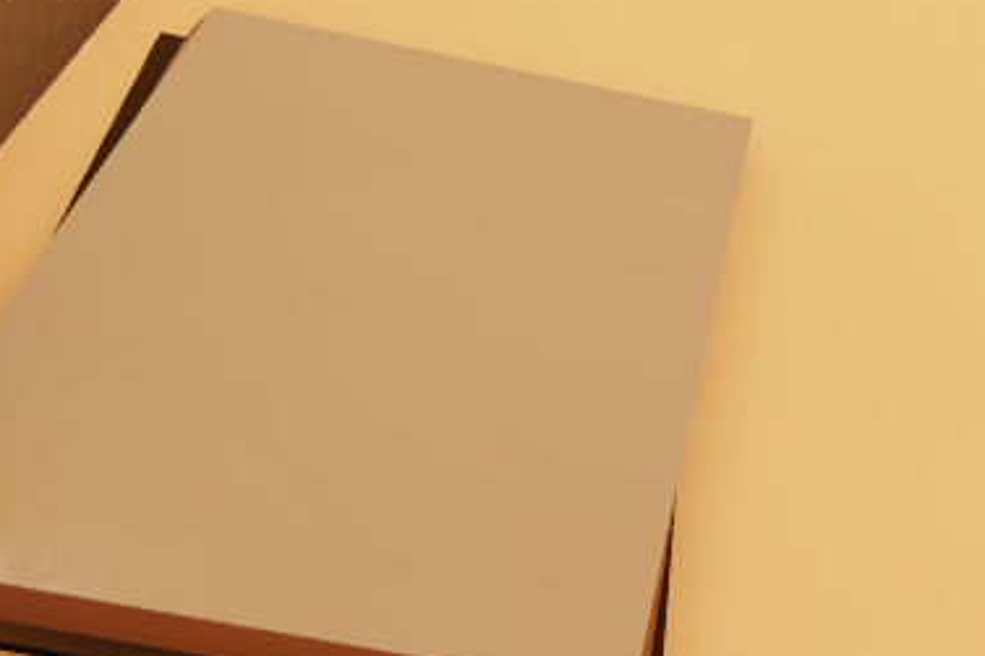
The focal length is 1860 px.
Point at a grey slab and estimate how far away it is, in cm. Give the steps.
Position in the image: (385, 495)
Edges: (0, 310), (689, 429)
Size in the image = sqrt((689 - 0)^2 + (429 - 310)^2) = 699 px
Real size: about 21.1 cm
Distance = focal length * real size / size in the image = 1860 * 21.1 / 699 = 56.1 cm
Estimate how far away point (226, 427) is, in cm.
53.9
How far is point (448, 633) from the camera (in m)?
0.498
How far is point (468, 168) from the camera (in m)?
0.659
